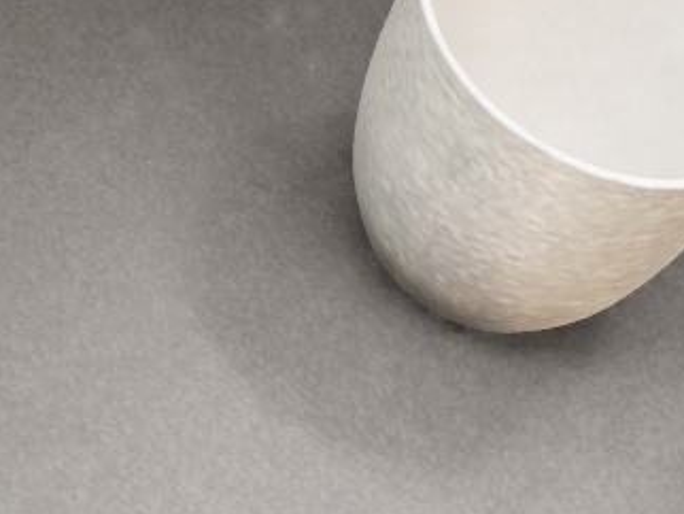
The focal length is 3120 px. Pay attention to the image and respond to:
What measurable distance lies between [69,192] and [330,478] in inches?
4.81

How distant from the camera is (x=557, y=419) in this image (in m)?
0.982

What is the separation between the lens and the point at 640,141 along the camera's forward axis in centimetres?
101.6

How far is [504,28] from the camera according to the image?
1014 mm

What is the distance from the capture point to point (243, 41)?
1.031 metres

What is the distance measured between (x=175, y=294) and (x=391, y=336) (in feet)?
0.232

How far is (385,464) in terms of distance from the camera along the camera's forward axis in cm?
94.8

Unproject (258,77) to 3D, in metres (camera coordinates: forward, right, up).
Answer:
(1.024, -0.028, 0.059)

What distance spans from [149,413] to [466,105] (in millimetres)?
132

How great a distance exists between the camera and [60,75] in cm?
99.5

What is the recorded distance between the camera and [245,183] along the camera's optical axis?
0.995m

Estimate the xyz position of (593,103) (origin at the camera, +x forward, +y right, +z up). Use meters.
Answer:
(1.024, 0.083, 0.051)

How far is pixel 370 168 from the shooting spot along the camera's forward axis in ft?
3.138

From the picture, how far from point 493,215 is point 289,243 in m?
0.091
